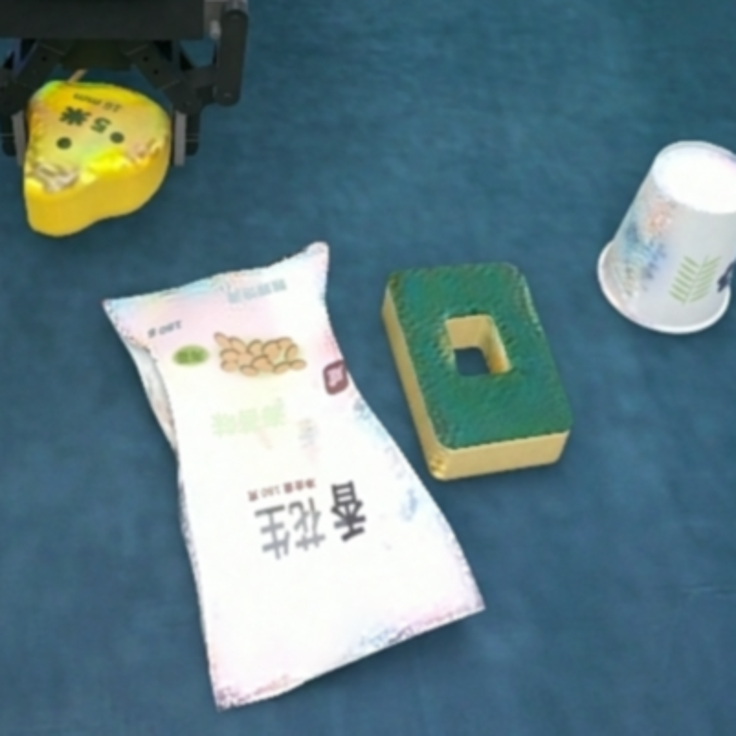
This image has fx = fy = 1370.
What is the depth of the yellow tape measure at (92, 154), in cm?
65.6
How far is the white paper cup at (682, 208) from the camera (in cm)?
72.7
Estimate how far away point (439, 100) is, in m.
0.841
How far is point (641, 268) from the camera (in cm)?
72.3
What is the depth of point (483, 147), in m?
0.819
